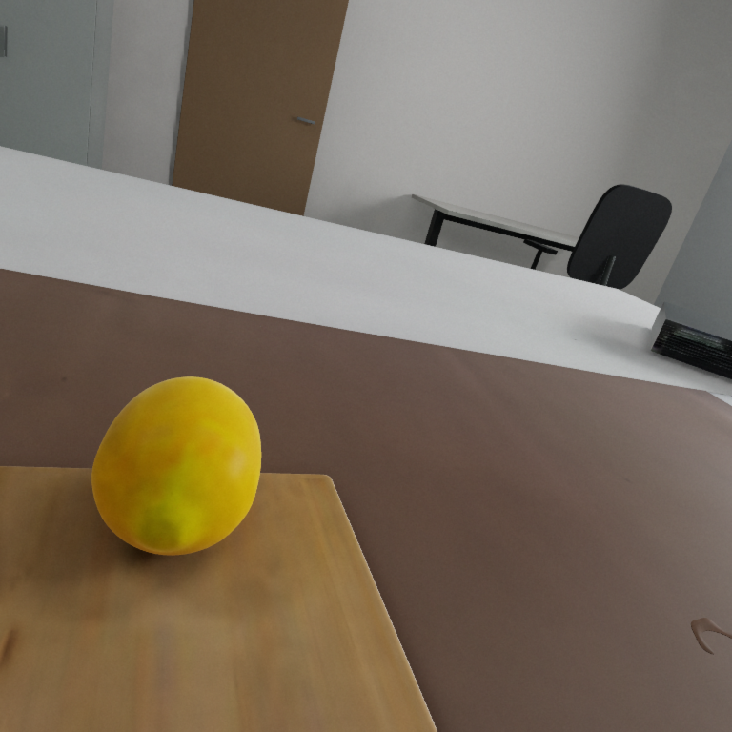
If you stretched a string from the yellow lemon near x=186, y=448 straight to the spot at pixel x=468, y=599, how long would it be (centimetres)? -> Approximately 15.4 centimeters
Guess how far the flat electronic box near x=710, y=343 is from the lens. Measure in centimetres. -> Approximately 84.0 centimeters
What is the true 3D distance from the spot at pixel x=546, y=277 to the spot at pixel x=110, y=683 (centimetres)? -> Approximately 140.5 centimeters
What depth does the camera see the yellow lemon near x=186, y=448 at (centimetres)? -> Approximately 19.2 centimeters
